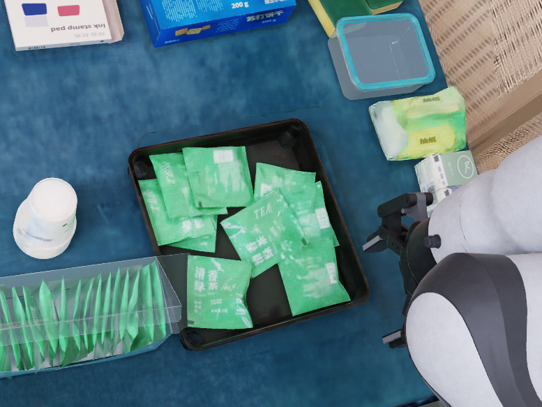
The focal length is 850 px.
I'd like the distance from the camera to the spot at (162, 175).
1. 112.1 cm
2. 172.7 cm
Answer:
1.
I'd like the distance from the camera to the green tea bag seen at (318, 276).
1. 115.9 cm
2. 226.2 cm
Answer:
1.
I'd like the distance from the camera to the blue cookie box seen at (190, 8).
1. 167.7 cm
2. 118.7 cm
Answer:
2.
I'd like the distance from the camera to the spot at (347, 190).
1. 124.1 cm
2. 220.2 cm
Answer:
1.
I'd like the distance from the camera to the spot at (340, 341).
1. 115.7 cm
2. 57.7 cm
3. 14.3 cm
4. 28.7 cm
Answer:
1.
